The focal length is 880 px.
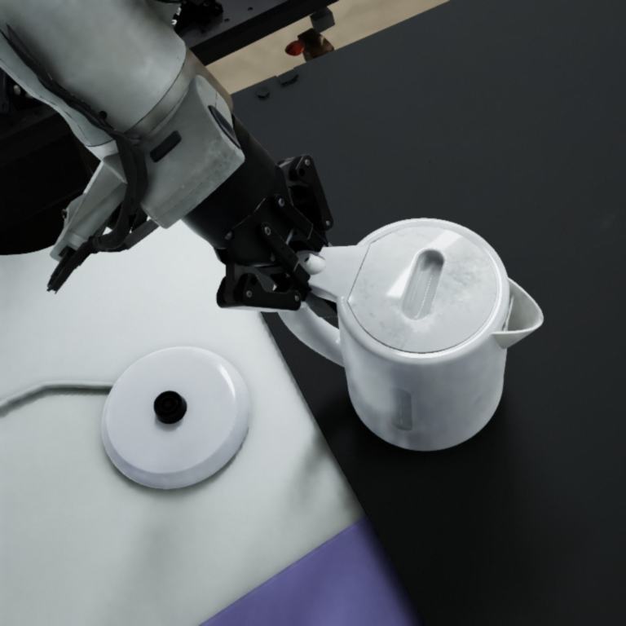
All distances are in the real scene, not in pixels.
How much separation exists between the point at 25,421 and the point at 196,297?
19.7 centimetres

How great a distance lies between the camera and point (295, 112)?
0.955 meters

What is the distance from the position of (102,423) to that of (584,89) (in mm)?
589

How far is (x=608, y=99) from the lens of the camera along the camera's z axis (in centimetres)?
90.7

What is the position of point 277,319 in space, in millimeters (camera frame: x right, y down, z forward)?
(-33, 6, 829)

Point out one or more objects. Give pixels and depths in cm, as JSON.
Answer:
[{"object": "white electric kettle", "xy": [440, 331], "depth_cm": 60.1}, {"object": "kettle cord", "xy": [53, 383], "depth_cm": 83.0}]

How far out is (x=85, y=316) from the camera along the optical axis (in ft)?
2.862

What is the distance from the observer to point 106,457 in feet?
2.607

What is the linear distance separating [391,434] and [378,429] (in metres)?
0.013

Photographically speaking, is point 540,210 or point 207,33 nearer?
point 540,210

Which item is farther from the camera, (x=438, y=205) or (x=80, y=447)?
(x=438, y=205)

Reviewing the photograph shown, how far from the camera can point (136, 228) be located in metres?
0.548

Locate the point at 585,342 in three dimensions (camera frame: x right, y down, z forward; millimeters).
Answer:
(239, 26, 775)

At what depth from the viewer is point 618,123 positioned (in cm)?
89.0

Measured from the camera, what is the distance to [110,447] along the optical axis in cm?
78.2

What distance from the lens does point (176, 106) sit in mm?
515

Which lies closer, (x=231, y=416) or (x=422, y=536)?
(x=422, y=536)

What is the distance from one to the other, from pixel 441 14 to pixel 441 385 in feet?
1.799
